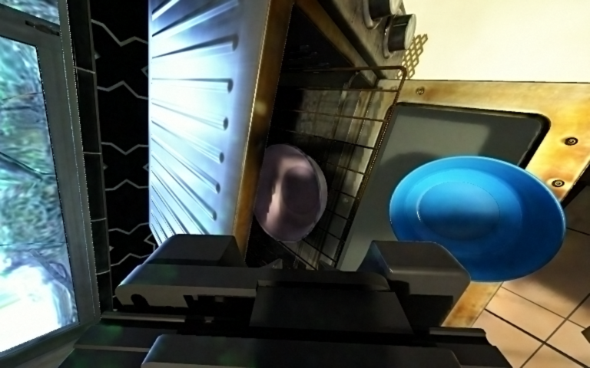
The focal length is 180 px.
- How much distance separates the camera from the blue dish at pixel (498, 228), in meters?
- 0.176 m
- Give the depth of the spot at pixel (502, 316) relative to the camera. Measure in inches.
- 34.0 in
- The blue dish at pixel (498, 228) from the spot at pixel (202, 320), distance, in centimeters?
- 26.0 cm
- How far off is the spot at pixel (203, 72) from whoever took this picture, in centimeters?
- 16.4 cm
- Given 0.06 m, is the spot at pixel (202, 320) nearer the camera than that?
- yep
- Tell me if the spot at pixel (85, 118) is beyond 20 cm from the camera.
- yep
